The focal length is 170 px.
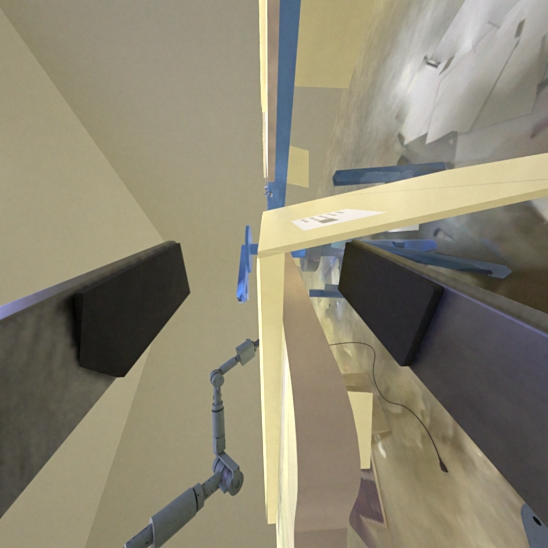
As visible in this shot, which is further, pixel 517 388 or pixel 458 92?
pixel 458 92

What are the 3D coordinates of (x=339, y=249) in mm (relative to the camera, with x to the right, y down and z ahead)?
(349, -130, 929)

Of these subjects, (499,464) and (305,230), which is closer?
(499,464)

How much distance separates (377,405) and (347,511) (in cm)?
189.4

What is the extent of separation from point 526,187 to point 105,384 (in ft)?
0.549

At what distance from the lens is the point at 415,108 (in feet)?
3.505

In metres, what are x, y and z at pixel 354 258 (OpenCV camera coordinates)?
(0.038, -0.007, 0.082)

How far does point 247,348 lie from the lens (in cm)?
87.0

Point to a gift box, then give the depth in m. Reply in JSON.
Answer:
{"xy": [342, 214], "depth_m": 0.109}

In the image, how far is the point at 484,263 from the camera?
67.5cm

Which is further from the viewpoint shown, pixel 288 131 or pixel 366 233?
pixel 288 131

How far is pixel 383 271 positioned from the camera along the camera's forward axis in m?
0.062

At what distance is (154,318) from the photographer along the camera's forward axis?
0.065m

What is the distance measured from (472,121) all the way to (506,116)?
0.439 feet

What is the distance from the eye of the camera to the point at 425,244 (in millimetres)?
949

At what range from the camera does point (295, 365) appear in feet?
0.233

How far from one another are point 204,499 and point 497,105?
185.2cm

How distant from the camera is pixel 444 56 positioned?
89.1 centimetres
